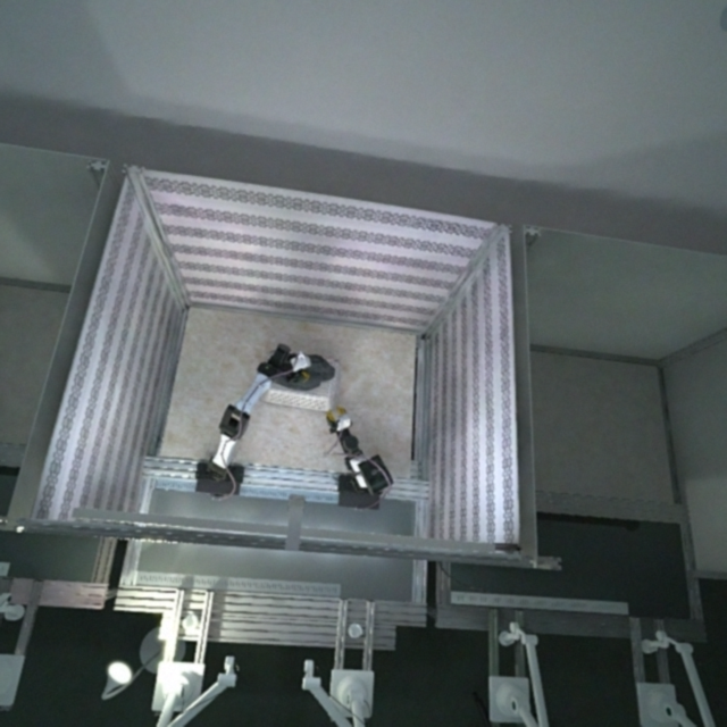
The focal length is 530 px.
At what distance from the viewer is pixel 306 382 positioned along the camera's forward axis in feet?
7.47

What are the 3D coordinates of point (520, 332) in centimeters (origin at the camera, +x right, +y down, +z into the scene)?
(50.5, -10.0, 168.7)

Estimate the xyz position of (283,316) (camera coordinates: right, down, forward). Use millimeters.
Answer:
(-389, -229, 2556)

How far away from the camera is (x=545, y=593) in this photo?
2.31 metres

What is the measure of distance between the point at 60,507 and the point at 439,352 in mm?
1643

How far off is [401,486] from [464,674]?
1.30m

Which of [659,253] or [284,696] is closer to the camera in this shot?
[659,253]

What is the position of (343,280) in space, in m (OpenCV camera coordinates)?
(-0.084, -0.352, 2.216)

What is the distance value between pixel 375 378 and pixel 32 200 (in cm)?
152.5

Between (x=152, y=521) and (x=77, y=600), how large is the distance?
3.481 feet

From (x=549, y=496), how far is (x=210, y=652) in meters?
1.89

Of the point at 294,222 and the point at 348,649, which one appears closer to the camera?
the point at 294,222

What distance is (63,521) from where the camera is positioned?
3.975 feet

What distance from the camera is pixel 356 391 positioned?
2469 mm

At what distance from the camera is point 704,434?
2.50 metres

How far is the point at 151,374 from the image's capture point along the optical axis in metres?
2.18

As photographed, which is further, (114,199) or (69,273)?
(69,273)

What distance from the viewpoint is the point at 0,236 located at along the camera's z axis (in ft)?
6.80

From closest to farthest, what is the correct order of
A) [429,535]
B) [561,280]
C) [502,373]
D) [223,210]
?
1. [502,373]
2. [223,210]
3. [561,280]
4. [429,535]

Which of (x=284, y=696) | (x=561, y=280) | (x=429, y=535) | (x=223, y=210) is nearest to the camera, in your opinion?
(x=223, y=210)

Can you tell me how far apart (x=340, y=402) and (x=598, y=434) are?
4.210 ft

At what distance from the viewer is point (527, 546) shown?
1.47 metres

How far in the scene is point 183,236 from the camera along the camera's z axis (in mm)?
1969
